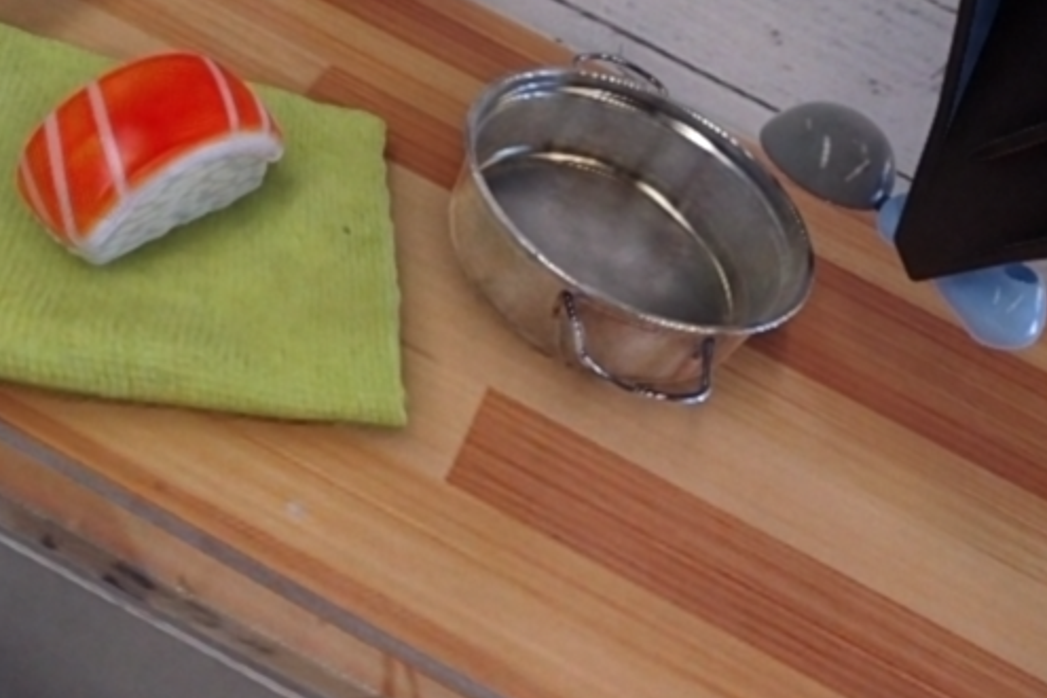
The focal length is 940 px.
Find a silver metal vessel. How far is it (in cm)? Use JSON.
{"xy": [684, 254], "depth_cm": 27.2}
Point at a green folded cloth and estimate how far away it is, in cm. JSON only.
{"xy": [218, 295], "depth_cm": 19.8}
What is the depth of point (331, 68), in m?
0.281
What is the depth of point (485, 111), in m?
0.247
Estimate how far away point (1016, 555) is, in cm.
23.3
